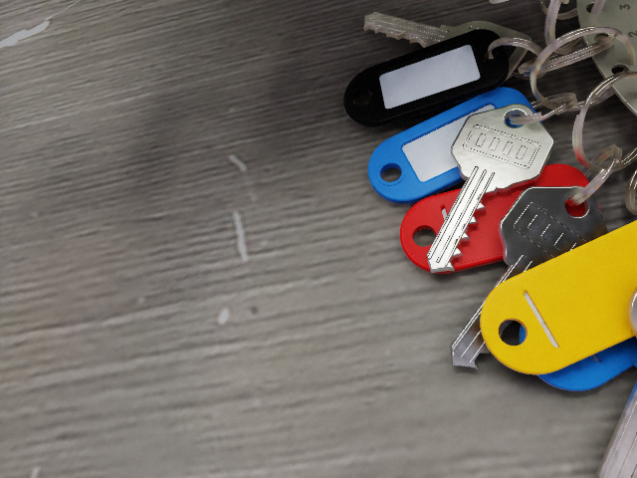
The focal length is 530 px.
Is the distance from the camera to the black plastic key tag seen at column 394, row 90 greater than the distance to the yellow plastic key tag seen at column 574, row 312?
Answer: Yes.
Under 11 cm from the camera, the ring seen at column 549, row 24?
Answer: No.
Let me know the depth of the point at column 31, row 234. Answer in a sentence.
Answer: The range from the camera to the point at column 31, row 234 is 17.6 cm.
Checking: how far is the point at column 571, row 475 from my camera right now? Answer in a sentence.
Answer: Measured from the camera, the point at column 571, row 475 is 11.3 cm away.
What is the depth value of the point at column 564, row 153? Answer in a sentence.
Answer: Along the camera's viewing axis, the point at column 564, row 153 is 14.7 cm out.
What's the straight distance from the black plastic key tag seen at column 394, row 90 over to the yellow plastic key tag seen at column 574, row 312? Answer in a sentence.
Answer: A string stretched from the black plastic key tag seen at column 394, row 90 to the yellow plastic key tag seen at column 574, row 312 would measure 8.3 cm.
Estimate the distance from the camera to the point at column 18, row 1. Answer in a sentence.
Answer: In camera coordinates, the point at column 18, row 1 has a depth of 23.8 cm.
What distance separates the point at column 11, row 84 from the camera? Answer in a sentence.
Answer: The photo places the point at column 11, row 84 at a depth of 21.3 cm.
